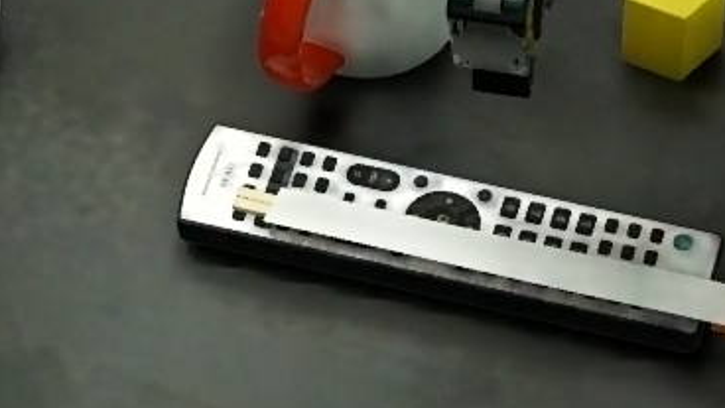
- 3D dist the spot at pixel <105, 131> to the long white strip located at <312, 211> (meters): 0.1
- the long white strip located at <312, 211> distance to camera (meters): 1.4
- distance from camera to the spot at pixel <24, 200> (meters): 1.4
